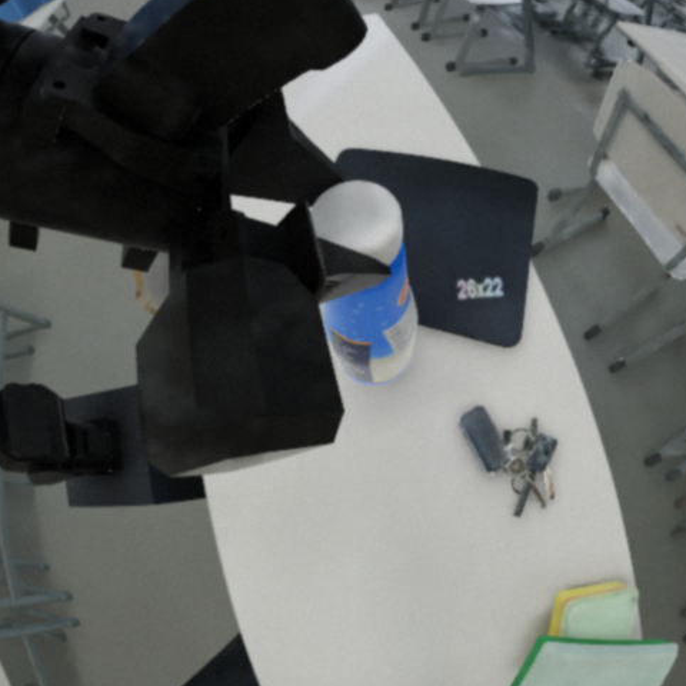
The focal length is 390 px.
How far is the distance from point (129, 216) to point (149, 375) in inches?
1.67

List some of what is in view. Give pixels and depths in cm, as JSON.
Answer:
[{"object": "green-topped yellow block", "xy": [602, 619], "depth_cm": 23.5}, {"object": "green rectangular block", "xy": [563, 663], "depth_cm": 20.3}]

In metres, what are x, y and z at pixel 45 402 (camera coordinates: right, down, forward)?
(-0.262, 0.063, 0.270)

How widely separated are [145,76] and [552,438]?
15.45 inches

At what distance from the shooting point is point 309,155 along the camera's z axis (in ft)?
0.48

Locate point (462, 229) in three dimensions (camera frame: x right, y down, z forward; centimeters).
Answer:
(13.6, -12.6, 40.8)

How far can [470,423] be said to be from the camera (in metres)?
0.34

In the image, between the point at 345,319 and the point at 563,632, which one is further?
the point at 563,632

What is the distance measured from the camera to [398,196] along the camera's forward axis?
0.43m

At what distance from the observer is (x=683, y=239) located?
601mm

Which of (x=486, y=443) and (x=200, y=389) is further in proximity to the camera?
(x=486, y=443)

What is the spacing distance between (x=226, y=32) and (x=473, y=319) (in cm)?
36.0

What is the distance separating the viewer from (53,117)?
0.06m

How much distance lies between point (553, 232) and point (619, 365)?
1.624ft

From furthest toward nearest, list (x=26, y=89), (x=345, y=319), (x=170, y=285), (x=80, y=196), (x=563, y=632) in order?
1. (x=563, y=632)
2. (x=345, y=319)
3. (x=170, y=285)
4. (x=80, y=196)
5. (x=26, y=89)

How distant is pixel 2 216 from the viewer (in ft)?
0.24

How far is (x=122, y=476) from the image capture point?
378 mm

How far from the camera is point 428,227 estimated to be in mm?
413
